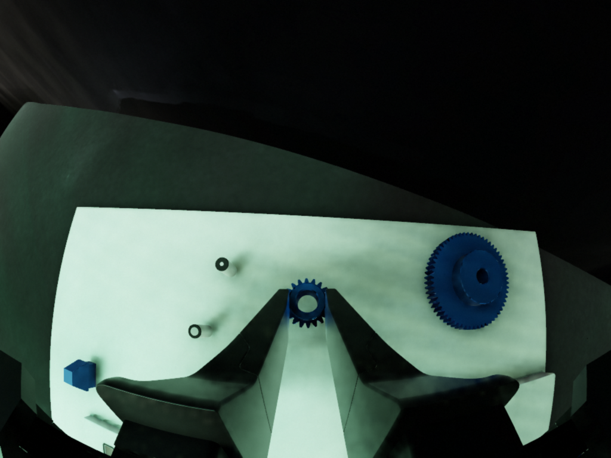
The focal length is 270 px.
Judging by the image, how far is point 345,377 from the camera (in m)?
0.071

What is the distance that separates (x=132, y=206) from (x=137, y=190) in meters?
0.014

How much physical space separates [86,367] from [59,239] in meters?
0.121

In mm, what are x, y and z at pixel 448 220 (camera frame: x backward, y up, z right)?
(-176, 6, 102)

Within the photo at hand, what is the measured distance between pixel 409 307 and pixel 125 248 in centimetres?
19.3

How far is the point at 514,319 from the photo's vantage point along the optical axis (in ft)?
0.472

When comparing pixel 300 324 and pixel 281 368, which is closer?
pixel 281 368

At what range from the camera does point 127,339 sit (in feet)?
0.465

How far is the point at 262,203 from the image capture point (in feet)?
0.593

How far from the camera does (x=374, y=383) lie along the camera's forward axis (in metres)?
0.053

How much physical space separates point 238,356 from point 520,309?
190mm

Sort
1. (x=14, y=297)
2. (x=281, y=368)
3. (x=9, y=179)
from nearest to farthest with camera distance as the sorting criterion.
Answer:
(x=281, y=368), (x=14, y=297), (x=9, y=179)

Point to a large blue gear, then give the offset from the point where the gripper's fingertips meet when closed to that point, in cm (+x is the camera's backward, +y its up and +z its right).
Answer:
(469, 292), offset (-2.1, -0.7, 9.4)

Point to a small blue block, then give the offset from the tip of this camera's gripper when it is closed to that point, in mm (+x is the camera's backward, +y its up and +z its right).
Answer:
(85, 370), offset (-9, -63, -144)

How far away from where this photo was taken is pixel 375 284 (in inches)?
6.12

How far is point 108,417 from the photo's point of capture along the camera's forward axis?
0.121 metres

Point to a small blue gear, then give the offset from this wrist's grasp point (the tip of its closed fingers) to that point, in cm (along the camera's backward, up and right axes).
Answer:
(294, 312), offset (0.5, -0.4, -0.4)

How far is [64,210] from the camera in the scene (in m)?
0.182

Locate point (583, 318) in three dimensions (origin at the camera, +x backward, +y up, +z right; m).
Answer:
(-0.144, -0.080, 0.251)

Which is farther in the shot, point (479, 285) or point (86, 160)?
point (86, 160)
